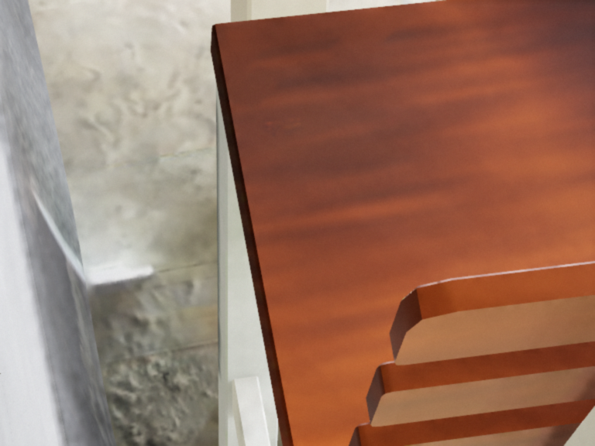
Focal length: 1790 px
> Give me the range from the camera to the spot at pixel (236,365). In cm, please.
Approximately 135.3 centimeters.
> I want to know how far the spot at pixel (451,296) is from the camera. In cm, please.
Approximately 53.5 centimeters.
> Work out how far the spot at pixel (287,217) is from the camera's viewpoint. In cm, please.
Approximately 103.9 centimeters.
